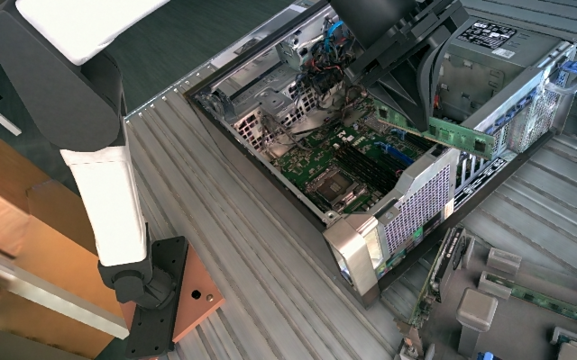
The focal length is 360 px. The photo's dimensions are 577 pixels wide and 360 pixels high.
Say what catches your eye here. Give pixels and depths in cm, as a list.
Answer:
- green ram module [443, 136]: 36.3 cm

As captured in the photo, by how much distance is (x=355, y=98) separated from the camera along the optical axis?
0.757 metres

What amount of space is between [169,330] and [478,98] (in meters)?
0.594

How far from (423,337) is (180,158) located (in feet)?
2.033

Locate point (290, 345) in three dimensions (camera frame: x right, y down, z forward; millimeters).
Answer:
(3, 232, 505)

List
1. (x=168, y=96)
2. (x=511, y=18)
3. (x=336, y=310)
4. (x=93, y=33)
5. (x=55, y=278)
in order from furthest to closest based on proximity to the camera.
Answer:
(x=55, y=278)
(x=168, y=96)
(x=511, y=18)
(x=336, y=310)
(x=93, y=33)

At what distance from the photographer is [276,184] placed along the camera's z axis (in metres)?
0.462

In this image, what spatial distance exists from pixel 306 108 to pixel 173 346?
0.508m

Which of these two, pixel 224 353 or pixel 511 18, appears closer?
pixel 224 353

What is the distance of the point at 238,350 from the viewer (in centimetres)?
52.4

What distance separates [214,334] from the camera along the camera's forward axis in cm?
55.0

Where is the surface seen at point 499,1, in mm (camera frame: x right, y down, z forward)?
(488, -413, 832)

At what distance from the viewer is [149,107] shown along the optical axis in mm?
1025

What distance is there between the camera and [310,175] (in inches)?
25.79

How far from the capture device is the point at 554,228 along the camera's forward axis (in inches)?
19.86

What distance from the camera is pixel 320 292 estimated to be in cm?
53.8

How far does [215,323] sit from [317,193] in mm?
265

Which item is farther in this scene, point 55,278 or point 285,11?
point 55,278
